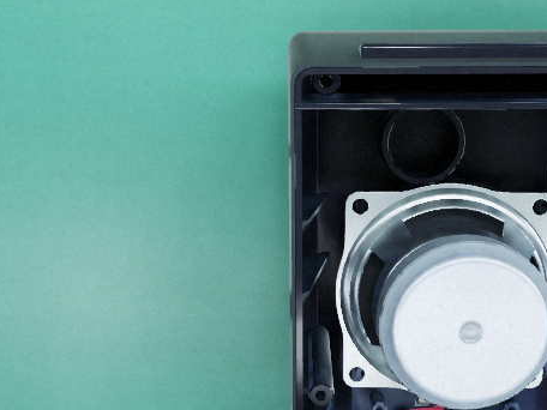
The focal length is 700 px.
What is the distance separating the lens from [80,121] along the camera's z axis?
0.23 metres

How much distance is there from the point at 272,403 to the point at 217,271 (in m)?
0.05

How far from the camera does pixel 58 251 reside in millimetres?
237

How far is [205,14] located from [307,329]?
102 mm

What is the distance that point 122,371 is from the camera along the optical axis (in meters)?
0.24

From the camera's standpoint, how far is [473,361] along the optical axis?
17.9cm

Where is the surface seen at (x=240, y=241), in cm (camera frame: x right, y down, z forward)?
(-1.1, 1.2, 23.3)

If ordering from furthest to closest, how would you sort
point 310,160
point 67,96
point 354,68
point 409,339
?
point 67,96 > point 310,160 > point 409,339 > point 354,68

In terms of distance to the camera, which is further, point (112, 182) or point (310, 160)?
point (112, 182)

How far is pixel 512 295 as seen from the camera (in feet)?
0.58

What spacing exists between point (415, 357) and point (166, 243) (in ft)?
0.31

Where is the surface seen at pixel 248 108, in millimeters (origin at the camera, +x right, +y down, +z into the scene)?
(-8, -31, 224)

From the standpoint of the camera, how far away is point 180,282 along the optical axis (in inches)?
9.33

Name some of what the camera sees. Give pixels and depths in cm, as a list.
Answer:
- silver speaker driver (472, 314): 17.7 cm

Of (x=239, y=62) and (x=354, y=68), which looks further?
(x=239, y=62)

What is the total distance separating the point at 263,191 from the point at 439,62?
0.307 ft

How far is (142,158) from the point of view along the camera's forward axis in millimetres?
230

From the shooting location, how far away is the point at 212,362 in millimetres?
242
